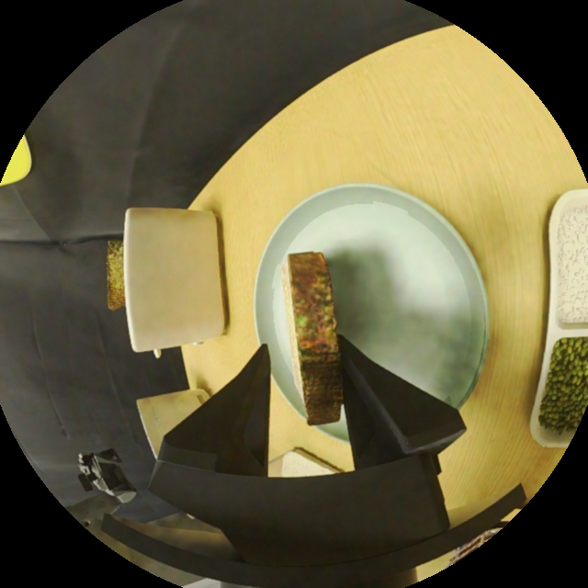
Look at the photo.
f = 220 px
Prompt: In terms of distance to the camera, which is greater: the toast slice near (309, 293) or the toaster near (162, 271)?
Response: toaster

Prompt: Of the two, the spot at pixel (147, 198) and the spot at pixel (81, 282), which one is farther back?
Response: spot at pixel (81, 282)

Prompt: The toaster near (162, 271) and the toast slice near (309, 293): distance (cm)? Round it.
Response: 26

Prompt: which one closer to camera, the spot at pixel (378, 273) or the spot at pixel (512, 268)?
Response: spot at pixel (512, 268)

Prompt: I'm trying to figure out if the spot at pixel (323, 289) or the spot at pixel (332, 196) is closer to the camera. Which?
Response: spot at pixel (323, 289)

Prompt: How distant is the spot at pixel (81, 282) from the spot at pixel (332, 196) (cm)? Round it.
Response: 103

